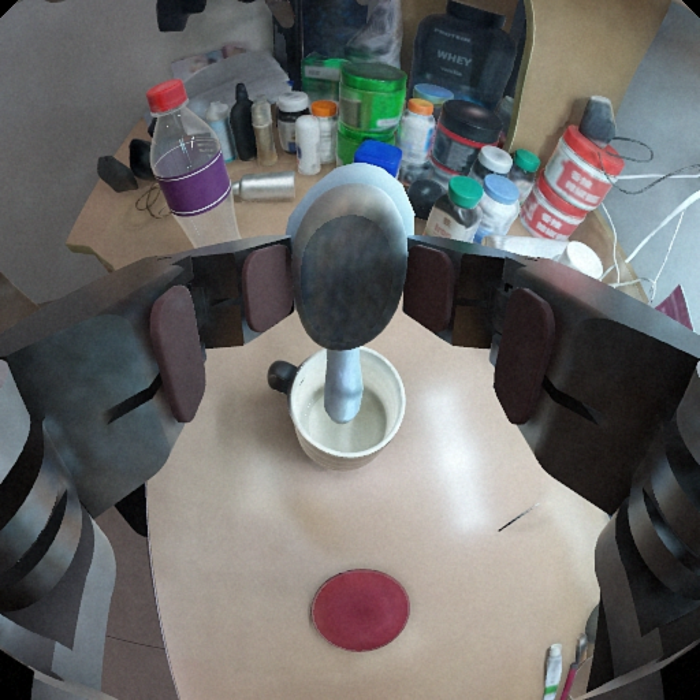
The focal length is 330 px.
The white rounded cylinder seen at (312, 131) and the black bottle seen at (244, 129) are 13cm apart.
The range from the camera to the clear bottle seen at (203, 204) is 26cm.
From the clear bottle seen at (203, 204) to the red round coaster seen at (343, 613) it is 40cm.
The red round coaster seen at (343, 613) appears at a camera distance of 25cm.
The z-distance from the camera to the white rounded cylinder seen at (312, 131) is 42cm.
